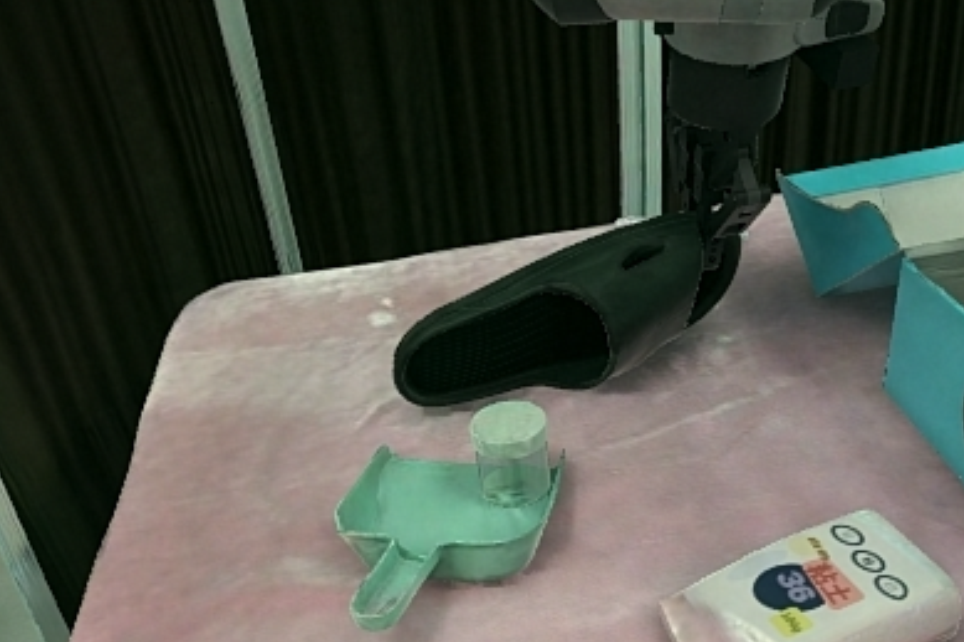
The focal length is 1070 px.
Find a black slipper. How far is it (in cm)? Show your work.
Pixel: (489, 350)
Endpoints: (404, 397), (740, 242)
Apparent size = sqrt((740 - 404)**2 + (397 - 242)**2) = 370 px
Actual size ~ 27.7 cm
Distance from the camera = focal length * actual size / apparent size = 1070 * 27.7 / 370 = 80.1 cm
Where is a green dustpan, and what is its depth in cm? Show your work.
Pixel: (462, 531)
Endpoints: (342, 536), (537, 542)
Apparent size = sqrt((537 - 342)**2 + (542 - 536)**2) = 195 px
Actual size ~ 11.7 cm
Distance from the camera = focal length * actual size / apparent size = 1070 * 11.7 / 195 = 64.2 cm
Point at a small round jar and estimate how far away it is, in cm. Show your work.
Pixel: (534, 472)
Endpoints: (480, 482), (549, 472)
Apparent size = sqrt((549 - 480)**2 + (482 - 472)**2) = 70 px
Actual size ~ 4.4 cm
Distance from the camera = focal length * actual size / apparent size = 1070 * 4.4 / 70 = 67.3 cm
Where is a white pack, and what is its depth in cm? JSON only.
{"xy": [757, 615], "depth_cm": 53.5}
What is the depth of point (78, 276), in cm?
123.3
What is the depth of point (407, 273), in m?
1.014
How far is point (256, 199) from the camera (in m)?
1.349
